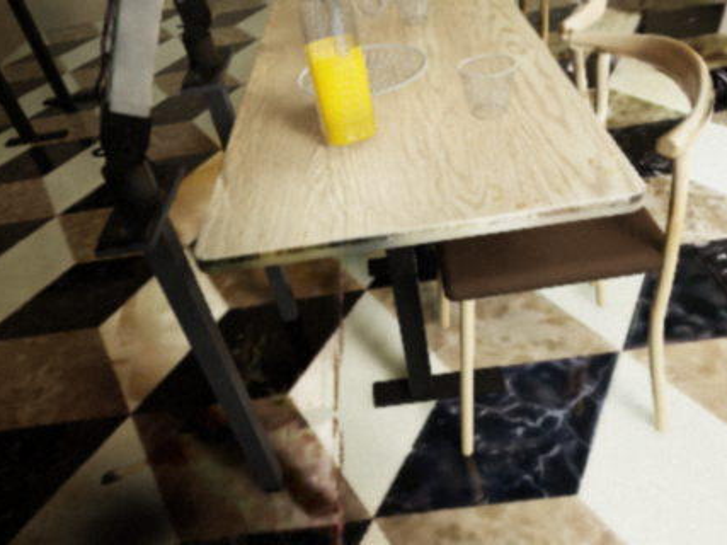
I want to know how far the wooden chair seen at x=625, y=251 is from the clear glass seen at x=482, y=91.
approximately 0.382 m
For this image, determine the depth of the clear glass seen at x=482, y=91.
approximately 0.929 m
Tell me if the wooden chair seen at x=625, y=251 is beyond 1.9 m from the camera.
no
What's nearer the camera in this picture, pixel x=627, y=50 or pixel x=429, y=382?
pixel x=627, y=50
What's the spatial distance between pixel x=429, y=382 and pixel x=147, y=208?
approximately 0.810 m
